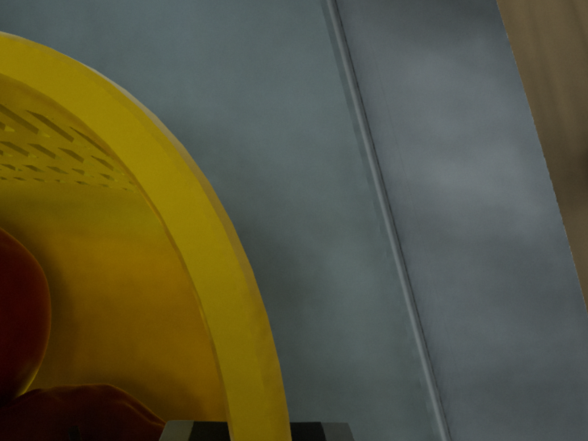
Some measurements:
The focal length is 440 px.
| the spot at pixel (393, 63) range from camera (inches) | 8 |
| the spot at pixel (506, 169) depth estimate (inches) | 8 |
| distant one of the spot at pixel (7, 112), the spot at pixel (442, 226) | spot at pixel (442, 226) |
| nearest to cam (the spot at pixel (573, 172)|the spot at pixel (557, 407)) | spot at pixel (557, 407) |
